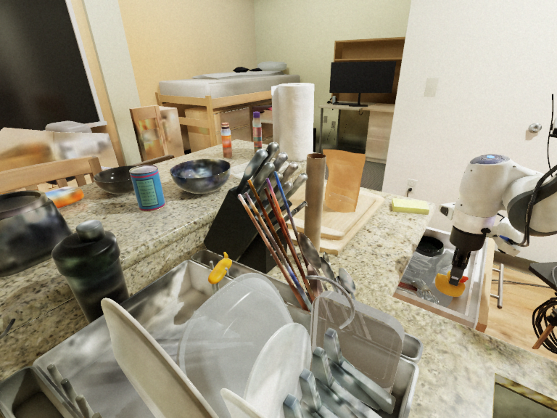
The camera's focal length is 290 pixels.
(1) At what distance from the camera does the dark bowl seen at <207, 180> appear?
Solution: 84.2 centimetres
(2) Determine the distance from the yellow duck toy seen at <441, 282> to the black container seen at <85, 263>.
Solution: 85.1 centimetres
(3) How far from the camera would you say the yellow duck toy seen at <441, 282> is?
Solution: 82.1 centimetres
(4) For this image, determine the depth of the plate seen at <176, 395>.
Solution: 20.6 centimetres
